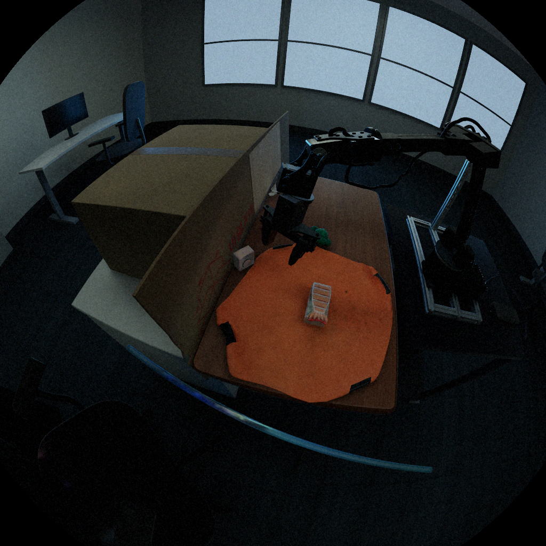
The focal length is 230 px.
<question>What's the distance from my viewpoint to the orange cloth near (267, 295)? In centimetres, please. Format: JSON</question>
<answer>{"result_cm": 40.5}</answer>
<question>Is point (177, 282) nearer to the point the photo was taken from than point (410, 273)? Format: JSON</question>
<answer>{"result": true}</answer>
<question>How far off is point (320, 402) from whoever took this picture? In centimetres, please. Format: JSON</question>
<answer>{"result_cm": 29.6}</answer>
